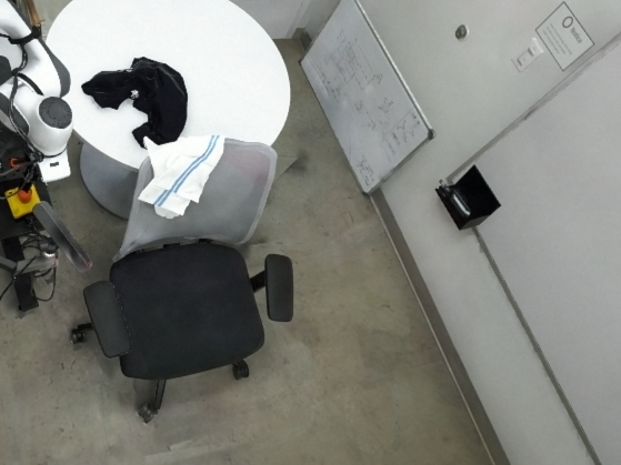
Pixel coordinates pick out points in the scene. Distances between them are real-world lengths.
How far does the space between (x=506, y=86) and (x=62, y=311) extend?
1887 mm

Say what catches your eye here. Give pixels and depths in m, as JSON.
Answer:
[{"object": "white towel", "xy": [196, 157], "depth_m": 1.620}, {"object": "black shirt", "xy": [162, 84], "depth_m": 1.901}, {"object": "office chair", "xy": [214, 307], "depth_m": 2.072}]

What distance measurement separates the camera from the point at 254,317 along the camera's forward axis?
210.9cm

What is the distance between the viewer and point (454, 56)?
2385mm

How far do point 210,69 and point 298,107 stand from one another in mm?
1083

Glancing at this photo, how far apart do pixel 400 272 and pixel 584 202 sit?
105.3 cm

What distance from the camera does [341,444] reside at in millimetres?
2486

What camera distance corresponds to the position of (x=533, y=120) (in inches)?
84.02

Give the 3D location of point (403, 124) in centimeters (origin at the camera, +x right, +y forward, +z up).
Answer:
(42.0, 270.7, 49.9)

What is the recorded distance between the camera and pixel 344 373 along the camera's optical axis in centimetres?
261.5

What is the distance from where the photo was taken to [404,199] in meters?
2.846

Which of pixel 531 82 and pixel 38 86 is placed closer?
pixel 38 86

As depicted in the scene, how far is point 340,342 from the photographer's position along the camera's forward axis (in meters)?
2.665

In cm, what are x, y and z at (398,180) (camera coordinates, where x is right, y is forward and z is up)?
(41.1, 285.9, 25.9)

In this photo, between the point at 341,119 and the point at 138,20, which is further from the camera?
the point at 341,119

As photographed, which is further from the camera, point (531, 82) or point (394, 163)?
point (394, 163)

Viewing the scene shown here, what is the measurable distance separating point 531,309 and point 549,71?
0.874 meters

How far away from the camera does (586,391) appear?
7.272ft
